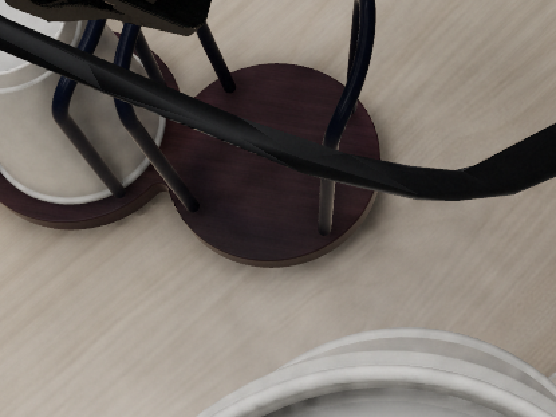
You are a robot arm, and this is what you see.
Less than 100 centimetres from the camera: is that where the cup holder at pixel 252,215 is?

Yes.

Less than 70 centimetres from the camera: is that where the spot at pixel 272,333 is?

Yes.

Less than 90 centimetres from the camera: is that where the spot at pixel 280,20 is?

Yes.

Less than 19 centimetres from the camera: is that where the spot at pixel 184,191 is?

No.

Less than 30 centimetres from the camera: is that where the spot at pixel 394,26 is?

No.

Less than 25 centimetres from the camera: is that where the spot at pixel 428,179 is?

Yes.

